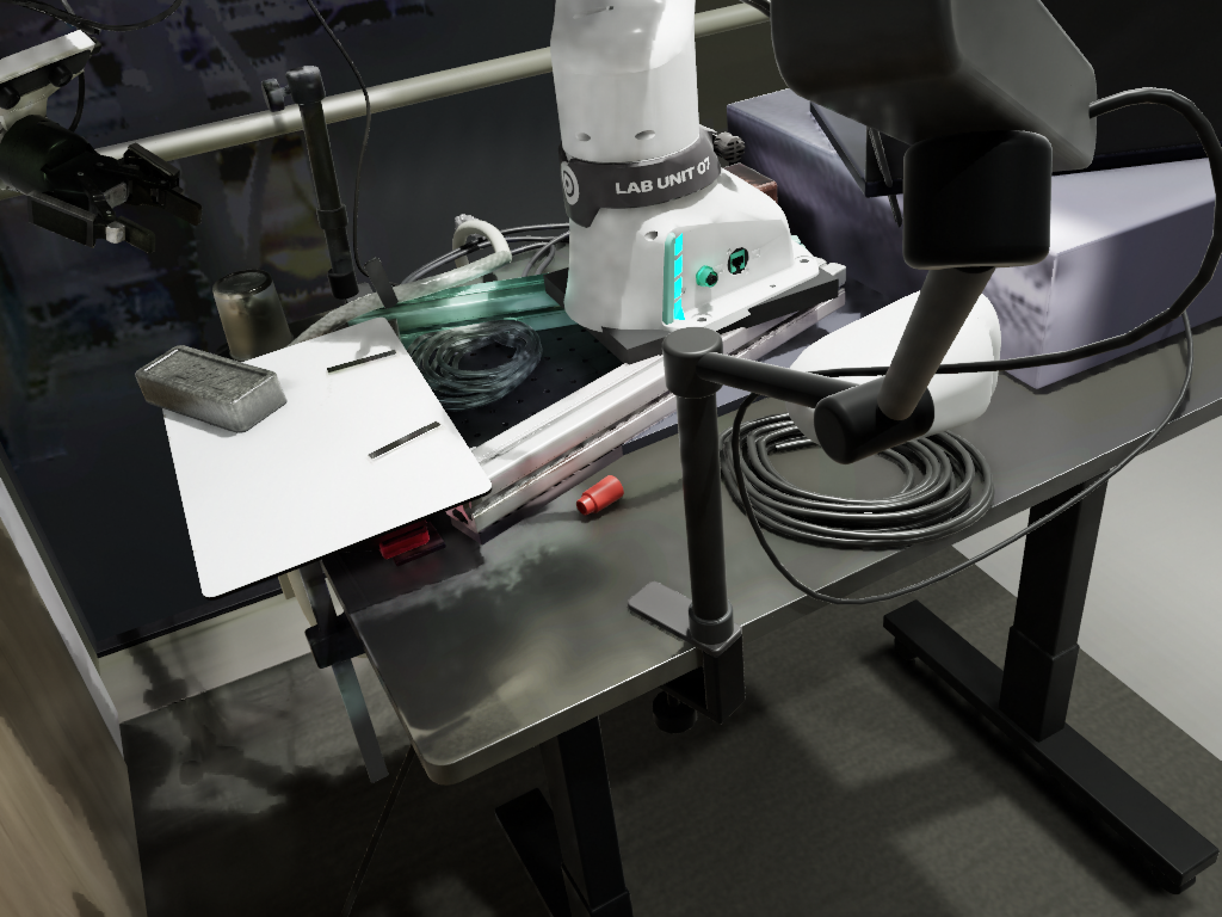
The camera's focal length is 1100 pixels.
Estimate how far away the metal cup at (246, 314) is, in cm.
102.8
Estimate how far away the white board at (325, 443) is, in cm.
79.6
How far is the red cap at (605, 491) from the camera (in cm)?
81.4
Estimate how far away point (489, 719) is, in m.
0.660
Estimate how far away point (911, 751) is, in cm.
171.3
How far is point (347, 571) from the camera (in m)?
0.788
